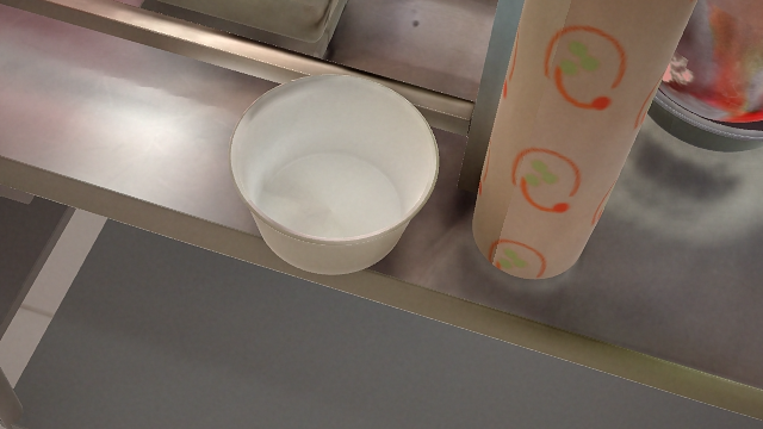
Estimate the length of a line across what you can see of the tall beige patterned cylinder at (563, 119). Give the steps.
Physical size: about 8.5 cm
Opposite edges: (501, 92), (630, 149)
Apparent size = sqrt((630 - 501)^2 + (149 - 92)^2) = 141 px
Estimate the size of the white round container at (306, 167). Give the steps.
Physical size: about 14.2 cm
Opposite edges: (270, 247), (385, 87)
Apparent size = sqrt((385 - 270)^2 + (247 - 87)^2) = 197 px
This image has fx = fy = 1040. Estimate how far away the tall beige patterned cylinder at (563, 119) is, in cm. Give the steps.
Distance = focal length * physical size / apparent size = 1040 * 8.5 / 141 = 62.7 cm
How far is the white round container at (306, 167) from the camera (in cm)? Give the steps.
Distance = focal length * physical size / apparent size = 1040 * 14.2 / 197 = 75.0 cm
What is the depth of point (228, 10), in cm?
82.1
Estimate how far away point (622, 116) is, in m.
0.586
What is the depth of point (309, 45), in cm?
82.9
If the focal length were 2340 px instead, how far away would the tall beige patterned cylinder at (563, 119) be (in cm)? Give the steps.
Distance = focal length * physical size / apparent size = 2340 * 8.5 / 141 = 141.1 cm
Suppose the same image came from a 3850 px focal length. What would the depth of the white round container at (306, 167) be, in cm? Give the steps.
Distance = focal length * physical size / apparent size = 3850 * 14.2 / 197 = 277.5 cm
